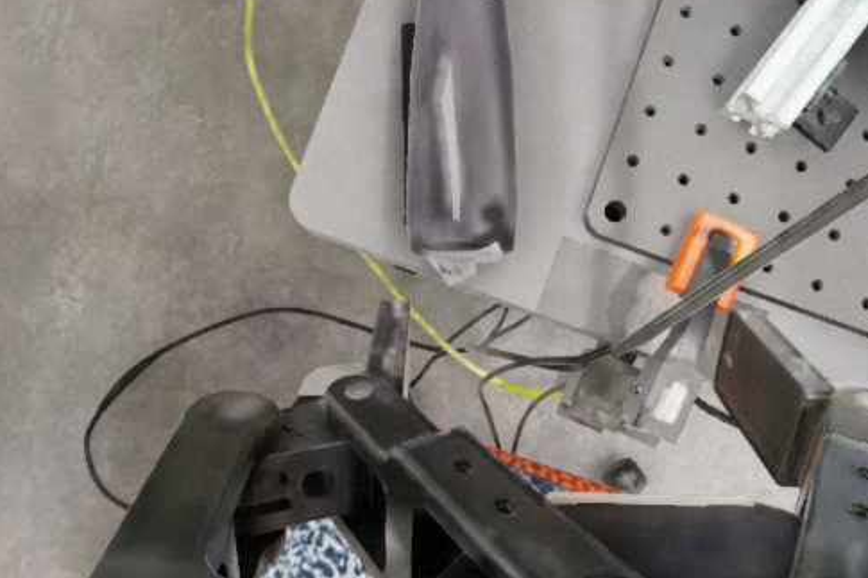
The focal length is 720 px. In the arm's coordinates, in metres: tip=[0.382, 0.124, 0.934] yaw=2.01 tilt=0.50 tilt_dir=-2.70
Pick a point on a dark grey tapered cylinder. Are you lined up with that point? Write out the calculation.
Dark grey tapered cylinder: pixel (466, 40)
Where the gripper would land: (448, 349)
Gap right in the image ≈ -0.017 m (measured in the arm's xy plane; from this camera angle, the point appears right of the landing spot)
Gap up in the image ≈ 0.126 m
Image right, in the arm's axes = (cos(yaw), sin(yaw)) = (cos(2.01), sin(2.01)) = (-0.425, 0.905)
Image up, in the arm's axes = (-sin(yaw), cos(yaw)) = (-0.905, -0.425)
Move = gap right × image right + gap up × image up = -0.017 × (-0.425, 0.905) + 0.126 × (-0.905, -0.425) = (-0.107, -0.069) m
New position = tip + move = (0.382, 0.124) + (-0.107, -0.069) = (0.275, 0.055) m
Distance to move = √((-0.107)² + (-0.069)²) = 0.127 m
Lined up (within 0.02 m)? 0.127 ≥ 0.02, so no
